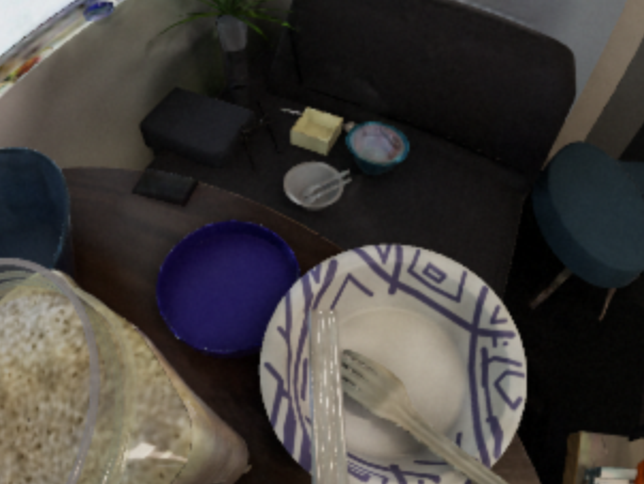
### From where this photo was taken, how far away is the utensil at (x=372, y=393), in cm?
20.7 cm

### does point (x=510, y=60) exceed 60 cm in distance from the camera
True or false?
true

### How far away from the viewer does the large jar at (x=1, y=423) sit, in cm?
10.3 cm

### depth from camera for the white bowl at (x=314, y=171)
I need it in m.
1.181 m

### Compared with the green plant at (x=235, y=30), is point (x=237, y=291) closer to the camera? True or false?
true

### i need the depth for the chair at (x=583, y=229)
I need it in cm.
109.5 cm

